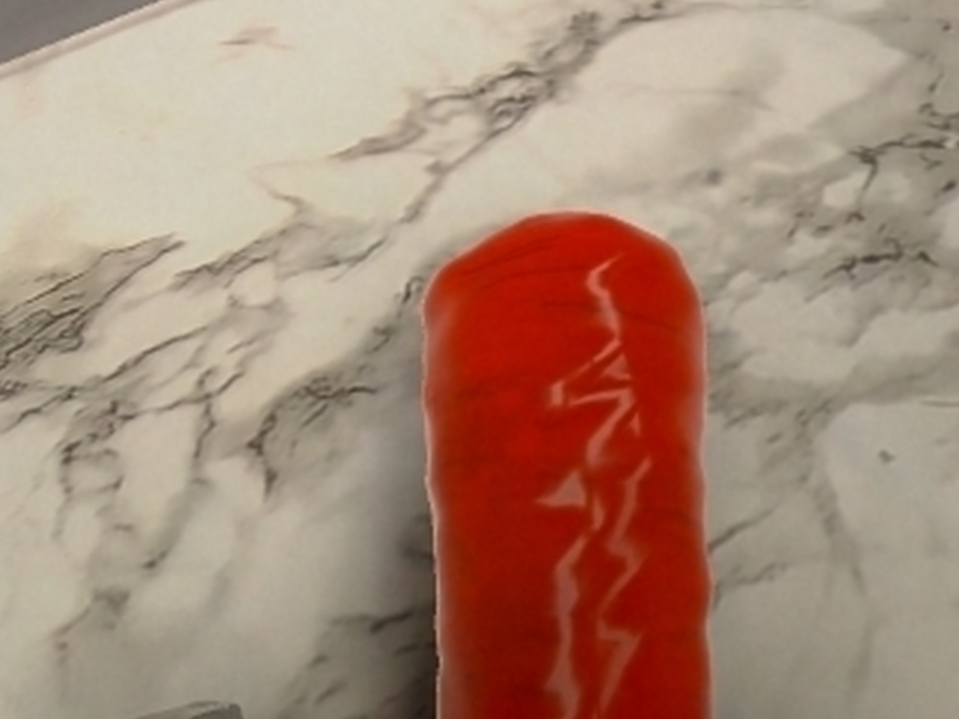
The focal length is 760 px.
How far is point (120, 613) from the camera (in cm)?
12.0
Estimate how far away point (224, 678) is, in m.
0.114
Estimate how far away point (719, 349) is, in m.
0.145
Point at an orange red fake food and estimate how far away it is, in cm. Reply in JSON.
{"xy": [559, 530], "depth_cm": 9.1}
